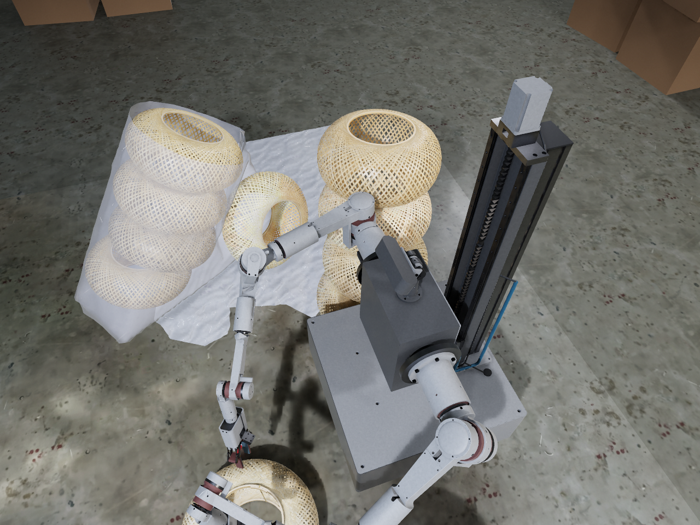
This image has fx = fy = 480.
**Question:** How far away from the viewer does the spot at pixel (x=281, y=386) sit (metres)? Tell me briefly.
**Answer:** I'd estimate 1.96 meters.

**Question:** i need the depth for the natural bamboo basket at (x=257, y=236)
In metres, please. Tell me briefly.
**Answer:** Estimated at 2.08 meters.

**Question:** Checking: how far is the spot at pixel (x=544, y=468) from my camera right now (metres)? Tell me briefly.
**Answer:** Approximately 1.77 meters.

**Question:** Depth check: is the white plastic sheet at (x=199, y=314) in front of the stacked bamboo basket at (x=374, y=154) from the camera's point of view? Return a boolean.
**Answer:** false

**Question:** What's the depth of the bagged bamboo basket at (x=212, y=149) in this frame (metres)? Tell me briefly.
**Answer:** That's 1.76 meters.

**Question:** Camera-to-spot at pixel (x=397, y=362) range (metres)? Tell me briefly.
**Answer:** The depth is 1.23 meters.

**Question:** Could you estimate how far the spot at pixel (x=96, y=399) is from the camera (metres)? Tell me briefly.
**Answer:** That's 1.92 meters.

